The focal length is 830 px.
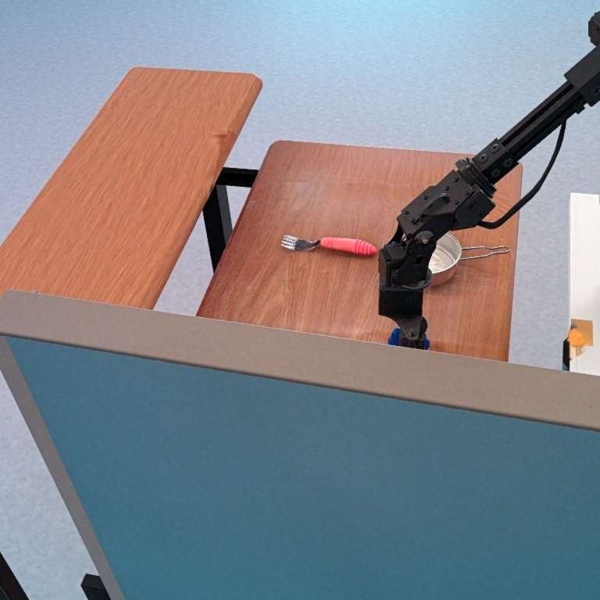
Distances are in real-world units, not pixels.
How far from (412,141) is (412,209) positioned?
5.600 feet

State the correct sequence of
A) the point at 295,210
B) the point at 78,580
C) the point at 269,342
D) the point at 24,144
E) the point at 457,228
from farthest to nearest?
the point at 24,144 > the point at 78,580 > the point at 295,210 > the point at 457,228 > the point at 269,342

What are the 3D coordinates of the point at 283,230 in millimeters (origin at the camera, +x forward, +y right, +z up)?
(1204, -23, 102)

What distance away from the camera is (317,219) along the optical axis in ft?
3.991

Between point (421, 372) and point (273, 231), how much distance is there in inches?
21.48

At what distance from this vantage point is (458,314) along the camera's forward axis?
105.8 cm

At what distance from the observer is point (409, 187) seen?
1.261m

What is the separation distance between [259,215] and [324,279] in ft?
0.575

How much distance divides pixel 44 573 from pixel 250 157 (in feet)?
4.475

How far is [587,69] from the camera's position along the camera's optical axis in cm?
76.1

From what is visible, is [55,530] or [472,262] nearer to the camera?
[472,262]

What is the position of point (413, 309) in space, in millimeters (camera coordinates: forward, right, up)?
(900, 124, -11)

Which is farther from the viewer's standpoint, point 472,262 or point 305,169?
point 305,169

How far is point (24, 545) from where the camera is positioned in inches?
61.72

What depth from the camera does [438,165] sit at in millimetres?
1298

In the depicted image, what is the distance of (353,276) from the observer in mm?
1123

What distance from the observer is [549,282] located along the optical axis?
2.001 m
